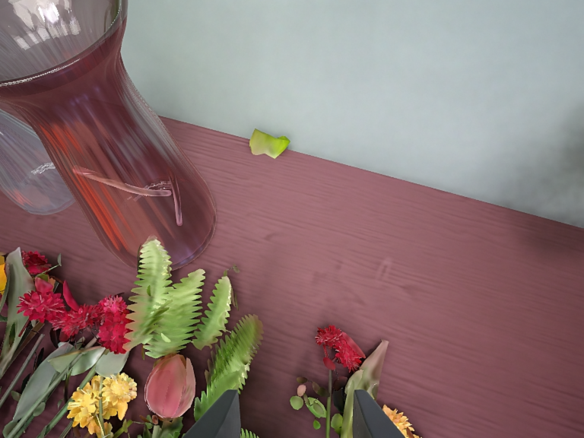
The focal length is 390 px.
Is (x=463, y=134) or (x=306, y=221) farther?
(x=306, y=221)

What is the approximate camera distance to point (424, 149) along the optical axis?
14.35 inches

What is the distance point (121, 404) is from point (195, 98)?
29.9 centimetres

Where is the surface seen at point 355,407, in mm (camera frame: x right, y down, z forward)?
(16, 47, 97)

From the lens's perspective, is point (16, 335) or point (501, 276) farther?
point (501, 276)

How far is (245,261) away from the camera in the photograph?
35.8 cm

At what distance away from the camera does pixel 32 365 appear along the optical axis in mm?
319

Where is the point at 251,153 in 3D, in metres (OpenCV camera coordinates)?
(-0.044, -0.070, 0.420)

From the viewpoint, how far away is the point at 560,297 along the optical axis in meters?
0.33

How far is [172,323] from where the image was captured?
308 mm

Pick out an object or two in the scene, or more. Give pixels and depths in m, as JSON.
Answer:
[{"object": "green fern leaves", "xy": [165, 316], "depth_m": 0.304}, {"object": "red flower stem", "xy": [42, 303], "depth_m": 0.281}, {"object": "pink tulip stem", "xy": [171, 396], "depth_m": 0.265}, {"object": "light yellow flowers", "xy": [117, 391], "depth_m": 0.277}]

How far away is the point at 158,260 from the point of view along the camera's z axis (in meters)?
0.31

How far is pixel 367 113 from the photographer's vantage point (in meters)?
0.35

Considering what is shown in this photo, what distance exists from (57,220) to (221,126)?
19.6 centimetres

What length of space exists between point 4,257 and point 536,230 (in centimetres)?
50.0

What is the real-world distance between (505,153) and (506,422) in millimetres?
213

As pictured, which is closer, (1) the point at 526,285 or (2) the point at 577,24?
(2) the point at 577,24

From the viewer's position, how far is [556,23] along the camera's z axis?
23.8 cm
